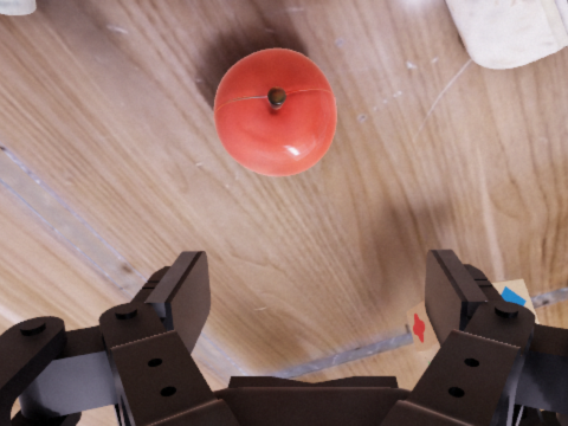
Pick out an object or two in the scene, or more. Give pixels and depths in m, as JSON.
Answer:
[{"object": "red toy apple", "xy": [292, 130], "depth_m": 0.207}]

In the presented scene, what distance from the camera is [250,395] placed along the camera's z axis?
0.085m

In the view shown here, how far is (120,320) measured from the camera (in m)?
0.110

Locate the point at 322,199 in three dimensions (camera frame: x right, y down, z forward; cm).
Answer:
(2.5, -0.9, 30.4)

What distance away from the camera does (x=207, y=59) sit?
0.789 ft

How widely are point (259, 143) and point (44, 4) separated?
116 millimetres

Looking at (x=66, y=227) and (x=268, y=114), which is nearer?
(x=268, y=114)

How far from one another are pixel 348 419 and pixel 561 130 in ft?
0.868

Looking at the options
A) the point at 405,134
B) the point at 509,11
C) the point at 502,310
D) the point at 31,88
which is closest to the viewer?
the point at 502,310

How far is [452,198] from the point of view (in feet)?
1.012

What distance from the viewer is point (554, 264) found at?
35.8cm

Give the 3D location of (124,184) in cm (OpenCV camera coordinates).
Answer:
(-9.3, -1.7, 28.9)

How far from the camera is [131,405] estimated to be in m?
0.075

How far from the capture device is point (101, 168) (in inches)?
11.07

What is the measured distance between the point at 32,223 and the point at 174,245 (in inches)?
3.38

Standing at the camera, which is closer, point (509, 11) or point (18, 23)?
point (509, 11)

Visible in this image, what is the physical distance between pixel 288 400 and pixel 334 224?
0.240 m

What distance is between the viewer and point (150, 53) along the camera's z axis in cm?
23.7
